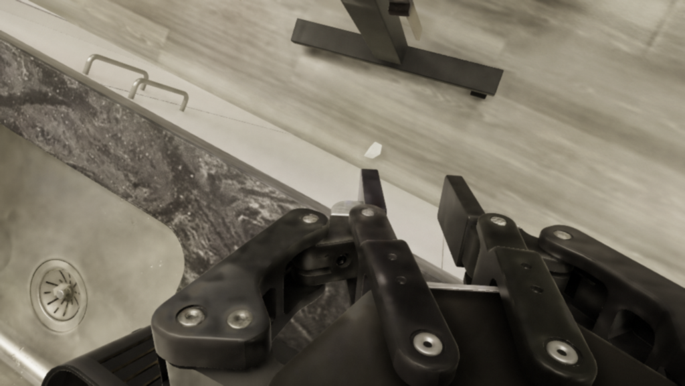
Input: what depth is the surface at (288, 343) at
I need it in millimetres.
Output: About 362 mm.
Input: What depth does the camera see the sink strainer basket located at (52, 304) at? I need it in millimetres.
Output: About 637 mm.
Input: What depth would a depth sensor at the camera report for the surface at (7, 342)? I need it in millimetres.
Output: About 634 mm.
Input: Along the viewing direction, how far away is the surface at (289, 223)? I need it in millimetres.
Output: About 116 mm.
